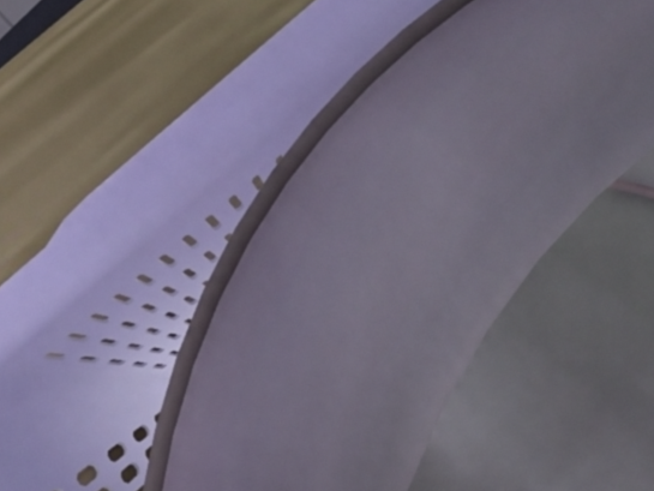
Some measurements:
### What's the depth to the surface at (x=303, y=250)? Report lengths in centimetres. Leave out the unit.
6.9

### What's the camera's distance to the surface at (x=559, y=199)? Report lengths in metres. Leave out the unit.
0.068

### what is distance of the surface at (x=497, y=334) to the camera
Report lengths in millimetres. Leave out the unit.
176

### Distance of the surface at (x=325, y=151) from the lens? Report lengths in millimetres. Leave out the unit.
71

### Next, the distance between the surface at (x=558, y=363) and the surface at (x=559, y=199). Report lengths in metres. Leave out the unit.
0.121

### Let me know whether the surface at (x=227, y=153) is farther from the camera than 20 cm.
No.

